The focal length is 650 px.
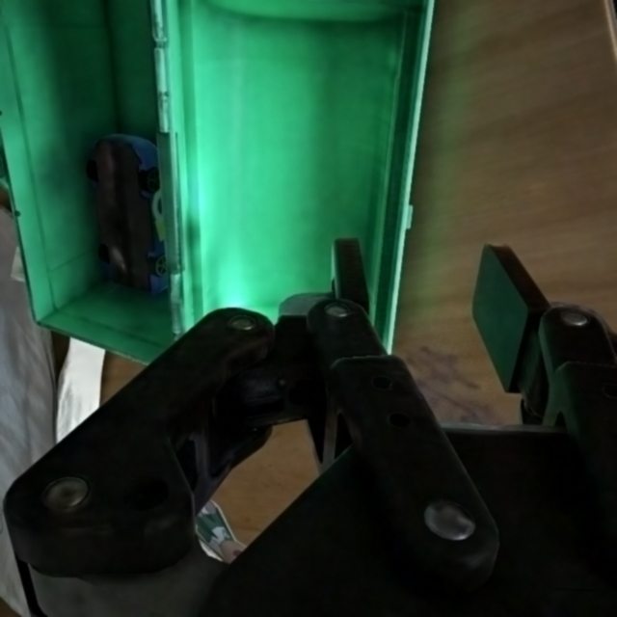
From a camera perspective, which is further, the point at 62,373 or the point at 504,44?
the point at 62,373

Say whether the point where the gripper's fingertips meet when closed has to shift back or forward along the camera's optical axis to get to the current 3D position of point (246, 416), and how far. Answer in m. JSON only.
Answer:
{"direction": "back", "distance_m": 0.048}

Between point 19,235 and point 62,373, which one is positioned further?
point 62,373

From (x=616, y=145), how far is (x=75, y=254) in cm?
21.5

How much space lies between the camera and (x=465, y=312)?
0.814ft

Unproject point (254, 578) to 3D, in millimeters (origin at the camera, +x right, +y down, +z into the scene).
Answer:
(-6, 31, 75)

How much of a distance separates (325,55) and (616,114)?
0.10m

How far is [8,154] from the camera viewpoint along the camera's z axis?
242 mm

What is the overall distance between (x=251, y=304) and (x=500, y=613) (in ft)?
0.67

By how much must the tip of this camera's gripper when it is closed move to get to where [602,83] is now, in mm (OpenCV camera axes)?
(60, -58, 23)

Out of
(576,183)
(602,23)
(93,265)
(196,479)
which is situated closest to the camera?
(196,479)

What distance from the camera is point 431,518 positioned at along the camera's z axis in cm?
7.5

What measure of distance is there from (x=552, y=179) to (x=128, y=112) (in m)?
0.18

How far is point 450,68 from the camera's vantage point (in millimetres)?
213

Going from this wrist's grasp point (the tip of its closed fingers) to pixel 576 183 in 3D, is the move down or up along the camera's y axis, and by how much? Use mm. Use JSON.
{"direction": "up", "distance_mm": 31}

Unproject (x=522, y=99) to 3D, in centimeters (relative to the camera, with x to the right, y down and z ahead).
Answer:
(6.8, -6.7, 20.7)

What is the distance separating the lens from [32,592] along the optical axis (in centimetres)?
9.0

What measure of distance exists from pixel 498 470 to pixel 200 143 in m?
0.16

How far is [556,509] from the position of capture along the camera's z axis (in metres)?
0.09

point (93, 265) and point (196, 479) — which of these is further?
point (93, 265)

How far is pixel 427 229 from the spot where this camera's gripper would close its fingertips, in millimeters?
73

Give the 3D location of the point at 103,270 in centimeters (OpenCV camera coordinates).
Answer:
(-9.5, -1.8, 30.1)

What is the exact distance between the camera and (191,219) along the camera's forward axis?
8.96 inches

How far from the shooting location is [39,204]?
25.8 centimetres

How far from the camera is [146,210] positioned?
0.27m

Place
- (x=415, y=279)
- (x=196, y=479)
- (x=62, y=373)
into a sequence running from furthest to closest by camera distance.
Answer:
(x=62, y=373)
(x=415, y=279)
(x=196, y=479)

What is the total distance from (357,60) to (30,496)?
18.6cm
